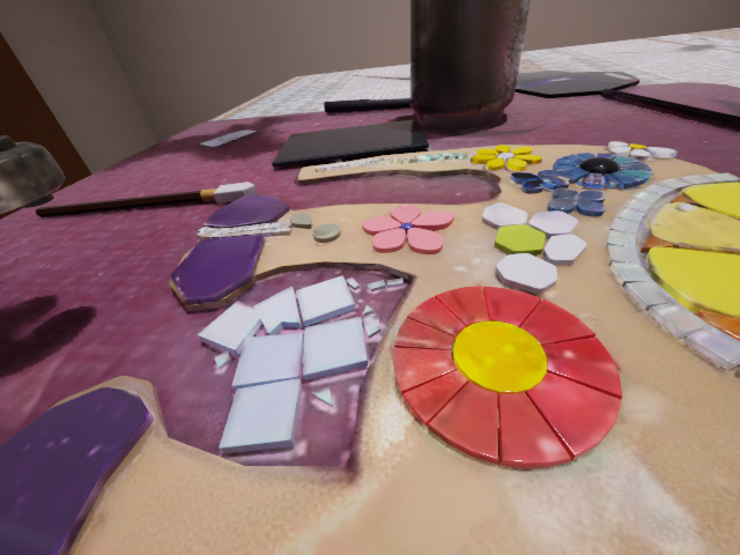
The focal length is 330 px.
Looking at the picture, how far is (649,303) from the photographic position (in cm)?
10.3

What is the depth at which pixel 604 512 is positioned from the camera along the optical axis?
0.066m

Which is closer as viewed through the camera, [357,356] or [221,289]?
[357,356]

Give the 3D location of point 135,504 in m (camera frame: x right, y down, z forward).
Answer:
(-0.054, 0.053, 0.076)

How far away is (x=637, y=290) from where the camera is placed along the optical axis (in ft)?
0.354

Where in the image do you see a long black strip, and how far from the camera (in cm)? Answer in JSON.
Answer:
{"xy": [681, 110], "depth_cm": 25.1}

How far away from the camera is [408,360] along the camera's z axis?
0.096m

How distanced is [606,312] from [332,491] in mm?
97

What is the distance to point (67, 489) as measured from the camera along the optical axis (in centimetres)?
7.8

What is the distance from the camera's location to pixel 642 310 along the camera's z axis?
0.344 feet

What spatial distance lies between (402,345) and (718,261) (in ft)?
0.376

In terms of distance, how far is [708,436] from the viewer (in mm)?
74

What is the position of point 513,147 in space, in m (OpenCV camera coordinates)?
(0.101, -0.091, 0.231)

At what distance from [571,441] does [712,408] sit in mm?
38

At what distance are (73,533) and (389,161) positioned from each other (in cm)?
22.4

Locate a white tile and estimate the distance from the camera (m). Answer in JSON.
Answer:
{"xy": [256, 367], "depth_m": 0.104}

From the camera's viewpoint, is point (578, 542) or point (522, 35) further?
point (522, 35)

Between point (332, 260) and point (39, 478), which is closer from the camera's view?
point (39, 478)

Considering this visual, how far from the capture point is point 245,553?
67 mm

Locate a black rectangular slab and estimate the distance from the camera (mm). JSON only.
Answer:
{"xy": [391, 140], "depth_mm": 268}
